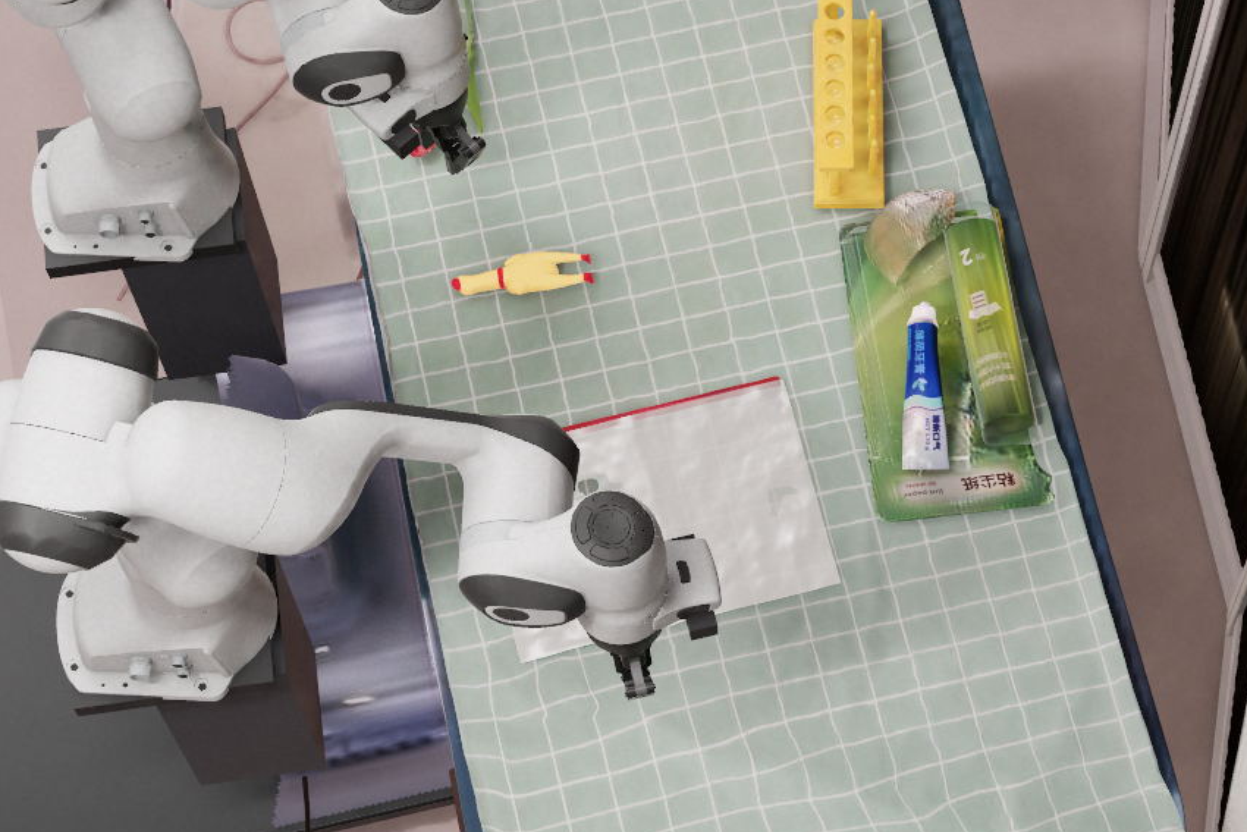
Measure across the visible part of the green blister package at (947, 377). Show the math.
Actual size ≈ 35.9 cm
Edges: (922, 189), (966, 513)
Apparent size = √((966 − 922)² + (513 − 189)²) = 327 px
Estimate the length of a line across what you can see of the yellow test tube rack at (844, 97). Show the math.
Actual size ≈ 7.5 cm
Edges: (814, 96), (882, 95)
Apparent size = √((882 − 814)² + (96 − 95)²) = 68 px
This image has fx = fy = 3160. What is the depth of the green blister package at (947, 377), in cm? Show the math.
Depth = focal length × actual size ÷ apparent size = 3160 × 35.9 ÷ 327 = 346.9 cm
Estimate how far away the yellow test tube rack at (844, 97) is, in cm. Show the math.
Depth = focal length × actual size ÷ apparent size = 3160 × 7.5 ÷ 68 = 348.5 cm
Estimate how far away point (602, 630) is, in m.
2.778
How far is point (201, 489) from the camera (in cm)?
252.2
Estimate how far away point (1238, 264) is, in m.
3.660
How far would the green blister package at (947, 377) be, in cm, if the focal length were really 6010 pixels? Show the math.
Depth = focal length × actual size ÷ apparent size = 6010 × 35.9 ÷ 327 = 659.8 cm
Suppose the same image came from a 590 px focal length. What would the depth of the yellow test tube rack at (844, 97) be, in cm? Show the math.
Depth = focal length × actual size ÷ apparent size = 590 × 7.5 ÷ 68 = 65.1 cm
